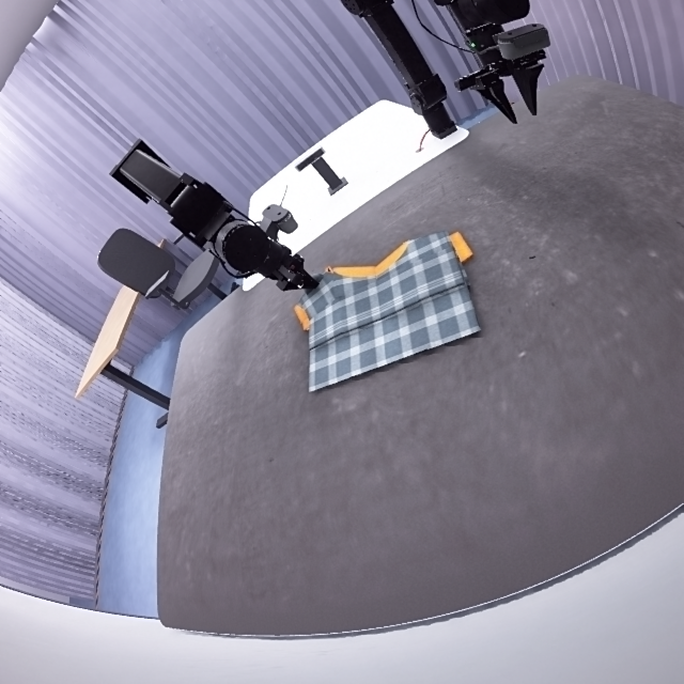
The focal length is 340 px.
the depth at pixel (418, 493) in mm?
341 millimeters
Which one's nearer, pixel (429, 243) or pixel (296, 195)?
Pixel (429, 243)
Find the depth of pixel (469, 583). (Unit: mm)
256 millimeters
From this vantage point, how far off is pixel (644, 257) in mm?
297 millimeters
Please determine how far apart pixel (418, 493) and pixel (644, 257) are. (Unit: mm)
394 millimeters
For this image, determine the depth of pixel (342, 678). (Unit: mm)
109 millimeters
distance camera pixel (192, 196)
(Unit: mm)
399 millimeters
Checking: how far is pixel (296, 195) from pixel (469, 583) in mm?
1059 millimeters
